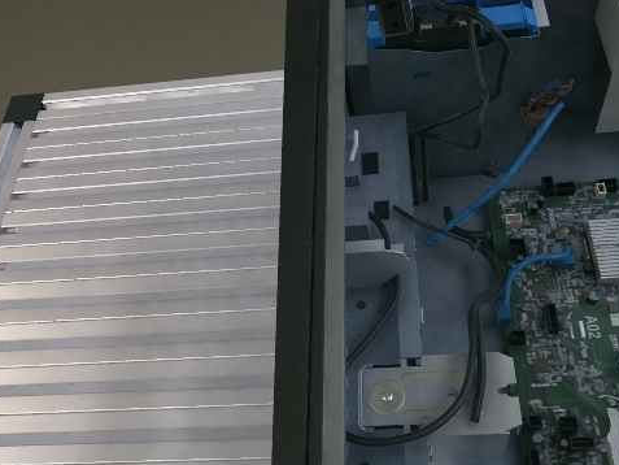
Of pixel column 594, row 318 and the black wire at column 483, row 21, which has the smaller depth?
black wire at column 483, row 21
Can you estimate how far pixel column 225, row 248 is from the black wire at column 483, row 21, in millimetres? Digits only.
301
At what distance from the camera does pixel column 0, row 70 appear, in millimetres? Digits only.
2083
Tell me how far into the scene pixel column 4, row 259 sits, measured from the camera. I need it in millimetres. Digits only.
619
